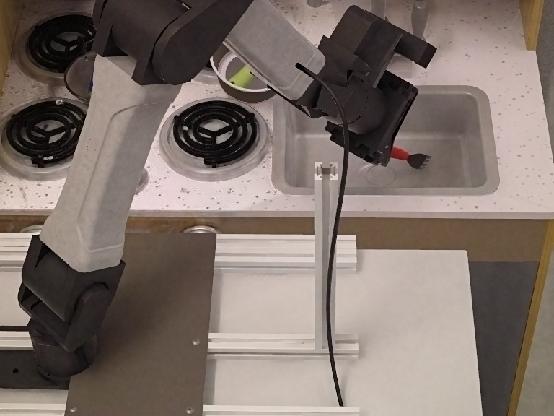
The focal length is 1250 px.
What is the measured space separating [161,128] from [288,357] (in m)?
0.41

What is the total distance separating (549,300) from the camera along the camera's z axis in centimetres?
210.0

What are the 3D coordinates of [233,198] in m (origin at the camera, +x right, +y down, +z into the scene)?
(-0.051, -0.011, 1.458)

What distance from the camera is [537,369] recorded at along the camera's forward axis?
201.0 cm

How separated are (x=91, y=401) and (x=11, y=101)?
518 millimetres

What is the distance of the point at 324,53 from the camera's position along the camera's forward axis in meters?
1.31

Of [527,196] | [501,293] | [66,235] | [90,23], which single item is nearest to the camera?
[66,235]

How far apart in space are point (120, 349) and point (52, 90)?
0.47 m

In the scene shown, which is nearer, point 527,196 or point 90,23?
point 527,196

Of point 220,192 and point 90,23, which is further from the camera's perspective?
point 90,23

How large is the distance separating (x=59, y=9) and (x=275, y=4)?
0.29 metres

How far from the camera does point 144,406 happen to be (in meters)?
1.20

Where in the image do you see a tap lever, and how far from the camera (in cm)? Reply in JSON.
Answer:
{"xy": [417, 27], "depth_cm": 154.1}

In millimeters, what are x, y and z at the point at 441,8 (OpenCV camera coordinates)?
(221, -268, 1676)

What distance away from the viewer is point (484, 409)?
1752 mm

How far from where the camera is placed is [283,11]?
167.9 centimetres

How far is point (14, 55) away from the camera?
163.3 centimetres

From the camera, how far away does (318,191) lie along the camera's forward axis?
1.06 meters
